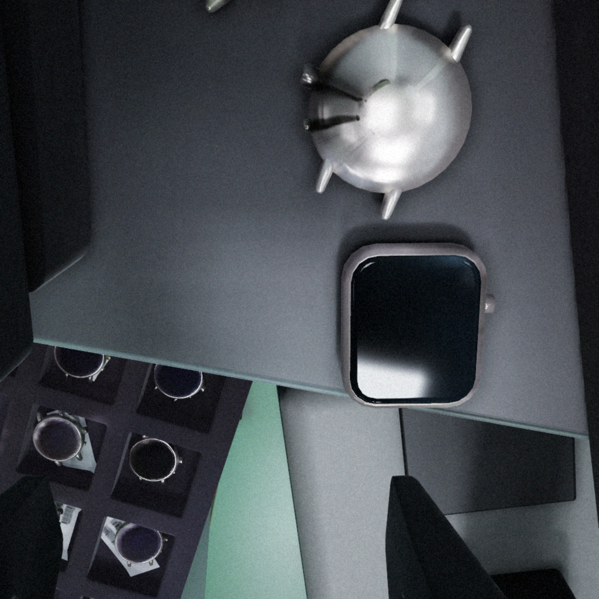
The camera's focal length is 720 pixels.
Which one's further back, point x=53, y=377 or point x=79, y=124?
point x=53, y=377
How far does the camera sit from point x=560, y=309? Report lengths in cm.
19.6
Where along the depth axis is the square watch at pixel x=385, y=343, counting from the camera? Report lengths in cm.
18.6
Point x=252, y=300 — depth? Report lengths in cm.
19.5
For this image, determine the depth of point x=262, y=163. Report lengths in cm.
18.5
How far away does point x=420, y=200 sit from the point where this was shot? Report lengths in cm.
18.8
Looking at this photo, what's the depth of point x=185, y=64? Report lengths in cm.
17.9
